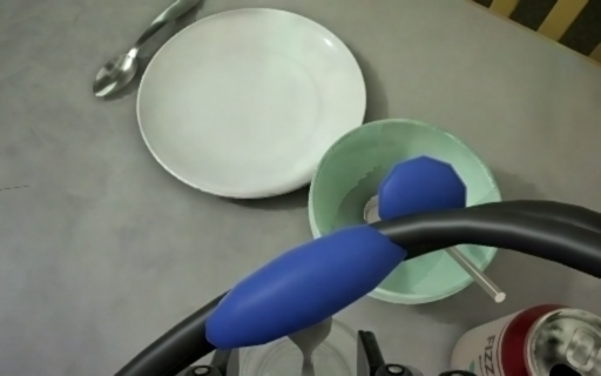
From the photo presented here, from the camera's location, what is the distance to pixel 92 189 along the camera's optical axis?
41.0 cm

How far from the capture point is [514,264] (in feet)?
1.278

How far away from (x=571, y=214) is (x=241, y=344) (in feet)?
0.185

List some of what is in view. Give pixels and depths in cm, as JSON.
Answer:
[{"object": "silver utensil", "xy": [487, 283], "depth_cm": 25.5}, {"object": "spoon", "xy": [113, 68], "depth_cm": 45.7}, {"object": "white plate", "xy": [245, 80], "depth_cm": 45.4}]

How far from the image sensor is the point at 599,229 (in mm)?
67

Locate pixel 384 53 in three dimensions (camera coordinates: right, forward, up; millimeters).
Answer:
(84, 475, 135)

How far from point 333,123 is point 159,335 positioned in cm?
23.2

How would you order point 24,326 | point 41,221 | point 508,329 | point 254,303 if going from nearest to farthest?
point 254,303 < point 508,329 < point 24,326 < point 41,221

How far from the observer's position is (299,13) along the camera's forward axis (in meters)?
0.494

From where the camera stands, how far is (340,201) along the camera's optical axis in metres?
0.393

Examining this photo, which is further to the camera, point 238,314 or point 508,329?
point 508,329

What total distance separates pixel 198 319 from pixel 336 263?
0.027 m

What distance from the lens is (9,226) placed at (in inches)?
15.57

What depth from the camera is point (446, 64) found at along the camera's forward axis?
47.1cm

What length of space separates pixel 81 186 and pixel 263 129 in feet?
0.546

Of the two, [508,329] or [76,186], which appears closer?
[508,329]

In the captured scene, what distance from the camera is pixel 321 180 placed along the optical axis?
363 mm

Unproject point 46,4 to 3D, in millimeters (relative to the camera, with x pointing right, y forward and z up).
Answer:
(-265, 494, 192)
